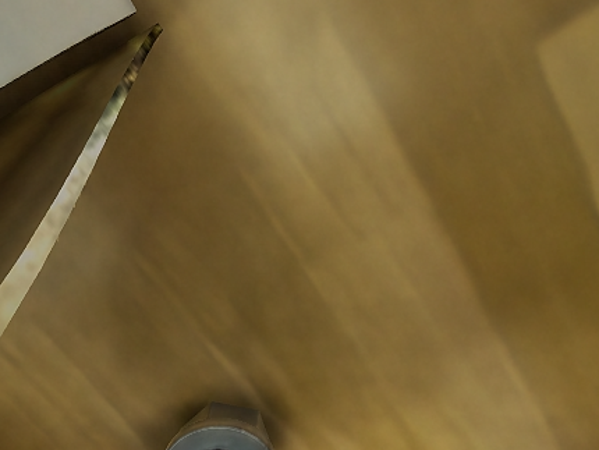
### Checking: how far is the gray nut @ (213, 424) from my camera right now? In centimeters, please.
I'd say 12.3 cm.

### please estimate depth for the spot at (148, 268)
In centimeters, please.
Around 11.9 cm.

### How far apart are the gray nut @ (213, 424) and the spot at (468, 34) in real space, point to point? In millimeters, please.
87 mm or so.

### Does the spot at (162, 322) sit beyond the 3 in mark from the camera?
yes

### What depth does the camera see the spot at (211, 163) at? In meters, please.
Depth: 0.112 m.

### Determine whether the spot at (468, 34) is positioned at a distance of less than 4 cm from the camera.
no

